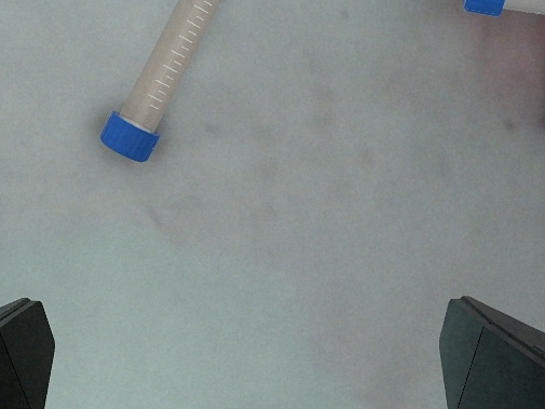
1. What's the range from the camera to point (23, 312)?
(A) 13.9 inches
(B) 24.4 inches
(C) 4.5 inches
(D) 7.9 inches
(C) 4.5 inches
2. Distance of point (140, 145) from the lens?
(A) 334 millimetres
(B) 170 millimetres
(A) 334 millimetres
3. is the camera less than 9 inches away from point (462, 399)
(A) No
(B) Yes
(B) Yes
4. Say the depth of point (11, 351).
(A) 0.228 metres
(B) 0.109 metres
(B) 0.109 metres
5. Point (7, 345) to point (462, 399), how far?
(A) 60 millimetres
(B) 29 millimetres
(A) 60 millimetres
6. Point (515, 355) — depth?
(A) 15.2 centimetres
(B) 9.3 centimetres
(B) 9.3 centimetres
